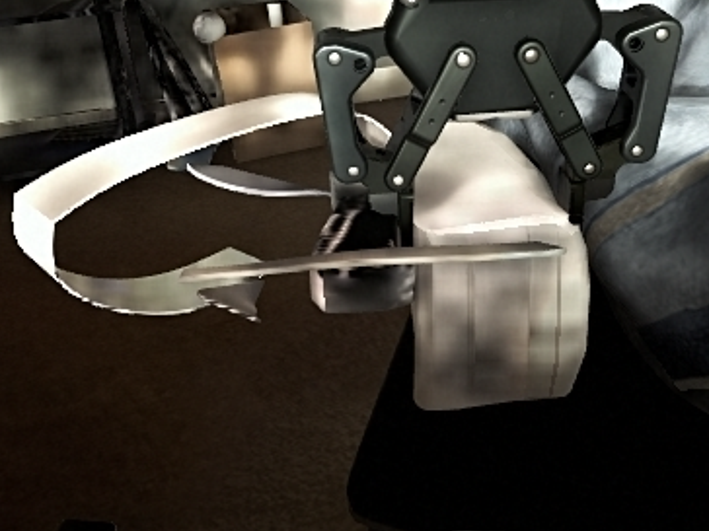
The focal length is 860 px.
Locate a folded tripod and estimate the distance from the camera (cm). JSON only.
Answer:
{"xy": [164, 43], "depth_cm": 217.4}

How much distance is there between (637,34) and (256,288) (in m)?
0.18

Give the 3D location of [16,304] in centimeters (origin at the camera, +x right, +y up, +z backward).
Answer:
(-61.4, -7.1, -154.5)

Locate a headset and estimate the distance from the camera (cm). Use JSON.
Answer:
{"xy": [470, 312], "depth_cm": 34.8}

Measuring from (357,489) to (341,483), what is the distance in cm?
68.7

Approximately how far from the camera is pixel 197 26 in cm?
191.9

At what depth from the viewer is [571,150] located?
1.156 feet

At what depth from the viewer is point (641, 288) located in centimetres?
38.7

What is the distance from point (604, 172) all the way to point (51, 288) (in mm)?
1396

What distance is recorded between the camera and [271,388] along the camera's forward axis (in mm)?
1253

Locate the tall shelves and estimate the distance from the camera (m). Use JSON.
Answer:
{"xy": [106, 2], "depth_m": 1.886}

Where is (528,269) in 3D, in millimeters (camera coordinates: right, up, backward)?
(69, -2, -346)

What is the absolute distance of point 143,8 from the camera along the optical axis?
6.981 feet

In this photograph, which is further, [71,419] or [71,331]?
[71,331]

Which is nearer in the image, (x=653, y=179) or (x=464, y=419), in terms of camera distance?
(x=653, y=179)

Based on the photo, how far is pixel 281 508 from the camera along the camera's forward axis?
3.397ft

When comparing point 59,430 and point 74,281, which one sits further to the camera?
point 59,430

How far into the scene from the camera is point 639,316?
39.3cm

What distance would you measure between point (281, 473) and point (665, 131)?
0.81 metres

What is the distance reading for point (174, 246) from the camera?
5.580ft
